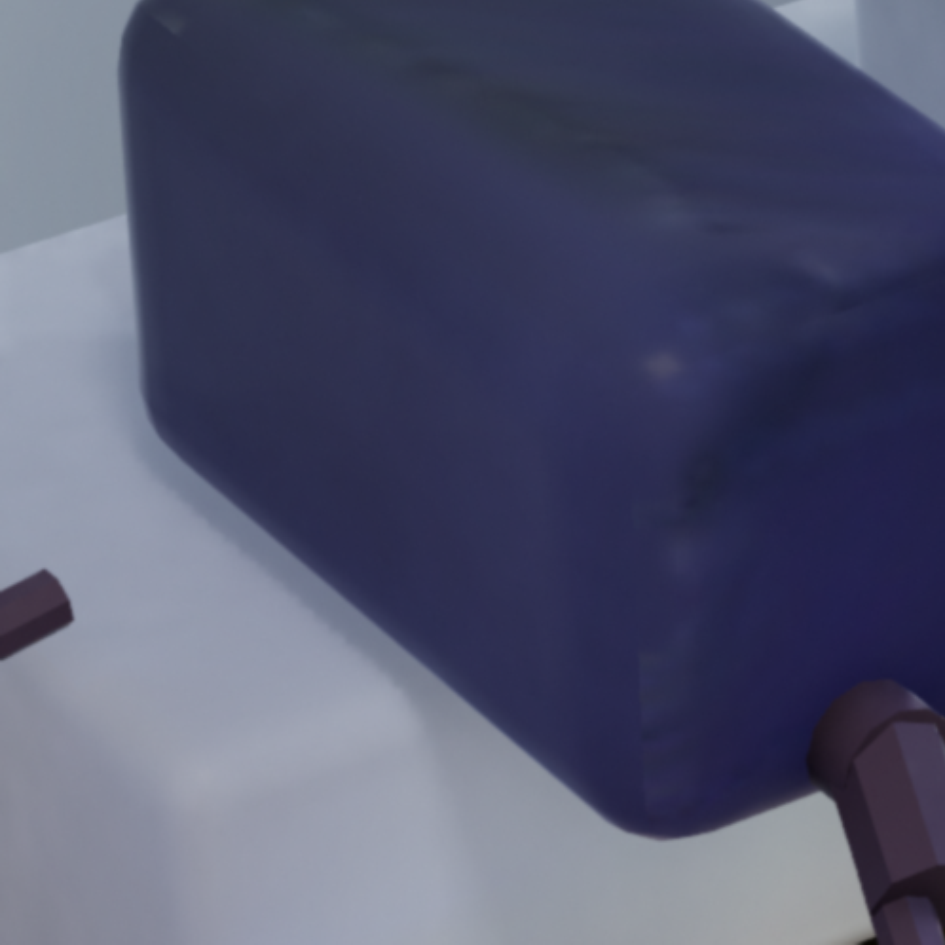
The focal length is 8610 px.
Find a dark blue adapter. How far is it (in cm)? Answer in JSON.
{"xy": [815, 556], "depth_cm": 47.8}
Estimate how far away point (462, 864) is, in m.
0.51
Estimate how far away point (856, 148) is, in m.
0.49
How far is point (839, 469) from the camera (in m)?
0.48
